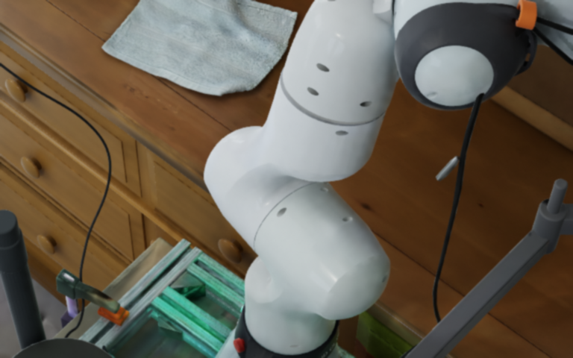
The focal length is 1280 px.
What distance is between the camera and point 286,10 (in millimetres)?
1961

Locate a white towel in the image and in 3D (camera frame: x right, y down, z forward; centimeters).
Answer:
(166, 45), at (-17.8, -19.8, 190.5)

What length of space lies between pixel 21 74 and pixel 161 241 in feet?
1.442

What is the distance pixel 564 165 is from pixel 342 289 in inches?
23.68

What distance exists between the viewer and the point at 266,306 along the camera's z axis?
143.9cm

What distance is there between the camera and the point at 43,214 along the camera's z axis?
2.407 meters

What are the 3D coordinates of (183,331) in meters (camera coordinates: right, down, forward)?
(-0.138, 0.205, 1.719)

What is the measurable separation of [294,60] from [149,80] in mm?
686

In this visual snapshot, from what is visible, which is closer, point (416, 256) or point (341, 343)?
point (416, 256)

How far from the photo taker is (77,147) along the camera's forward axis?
2126mm

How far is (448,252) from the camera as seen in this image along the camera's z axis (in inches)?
66.80

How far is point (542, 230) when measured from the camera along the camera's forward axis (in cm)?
116.8

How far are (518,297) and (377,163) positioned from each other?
0.279 metres

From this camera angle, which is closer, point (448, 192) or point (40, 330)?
point (40, 330)

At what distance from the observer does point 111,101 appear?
6.056 feet

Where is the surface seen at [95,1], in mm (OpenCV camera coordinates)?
(-294, -272, 1970)

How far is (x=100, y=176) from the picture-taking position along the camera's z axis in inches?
83.22

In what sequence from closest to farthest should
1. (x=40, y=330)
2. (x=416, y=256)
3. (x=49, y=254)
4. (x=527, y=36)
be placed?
(x=527, y=36), (x=40, y=330), (x=416, y=256), (x=49, y=254)
